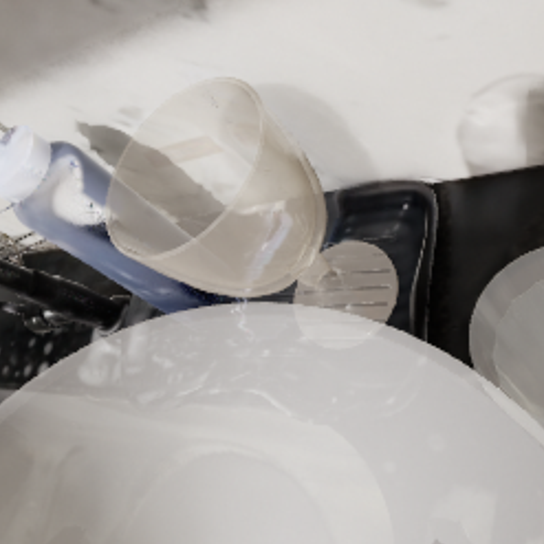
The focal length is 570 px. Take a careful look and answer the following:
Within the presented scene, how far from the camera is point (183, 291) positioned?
1.320ft

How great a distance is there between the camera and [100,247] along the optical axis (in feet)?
1.161

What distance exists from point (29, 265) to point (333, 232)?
0.394 metres

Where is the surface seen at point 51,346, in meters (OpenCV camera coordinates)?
(-0.217, 0.073, 0.563)

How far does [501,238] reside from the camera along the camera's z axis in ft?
1.141

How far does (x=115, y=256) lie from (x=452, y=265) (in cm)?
21.2

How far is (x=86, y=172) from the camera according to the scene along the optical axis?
1.098 feet

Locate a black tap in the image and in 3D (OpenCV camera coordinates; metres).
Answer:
[49,300], at (-0.176, 0.022, 0.452)

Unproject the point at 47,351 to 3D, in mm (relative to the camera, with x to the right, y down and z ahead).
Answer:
(-222, 77, 565)

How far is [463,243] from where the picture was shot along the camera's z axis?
36.1 cm

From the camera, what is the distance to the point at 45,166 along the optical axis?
1.053 feet

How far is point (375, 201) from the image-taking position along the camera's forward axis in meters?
0.405

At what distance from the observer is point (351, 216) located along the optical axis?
0.415 meters
